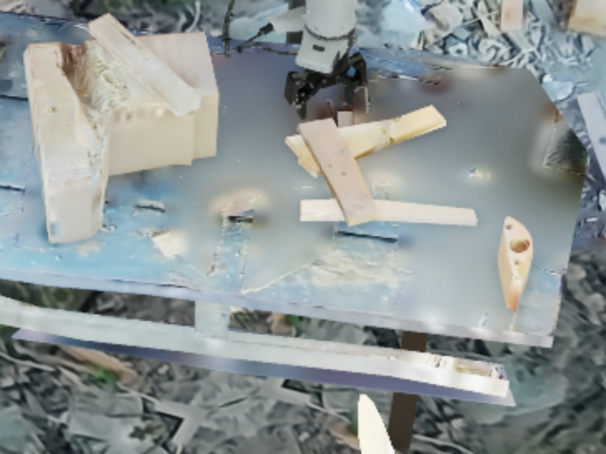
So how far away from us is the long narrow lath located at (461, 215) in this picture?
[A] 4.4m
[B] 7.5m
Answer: A
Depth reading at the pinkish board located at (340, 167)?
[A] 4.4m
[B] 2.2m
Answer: A
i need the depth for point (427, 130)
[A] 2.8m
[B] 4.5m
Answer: B
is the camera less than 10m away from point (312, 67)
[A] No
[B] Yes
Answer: B
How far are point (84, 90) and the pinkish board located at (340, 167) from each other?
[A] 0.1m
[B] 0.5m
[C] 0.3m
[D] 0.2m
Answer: B
